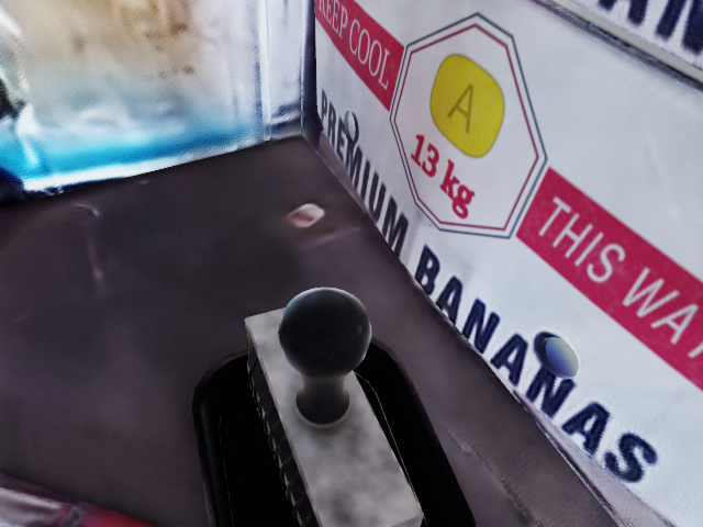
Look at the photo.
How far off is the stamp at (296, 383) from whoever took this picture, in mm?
264 mm.
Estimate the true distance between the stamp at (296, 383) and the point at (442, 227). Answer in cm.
19.5 cm.
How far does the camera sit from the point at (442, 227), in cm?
41.9 cm.
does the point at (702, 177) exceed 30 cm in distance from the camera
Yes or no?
No.
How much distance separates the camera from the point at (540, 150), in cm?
32.6 cm.
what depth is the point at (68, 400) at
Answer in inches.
15.7 in.
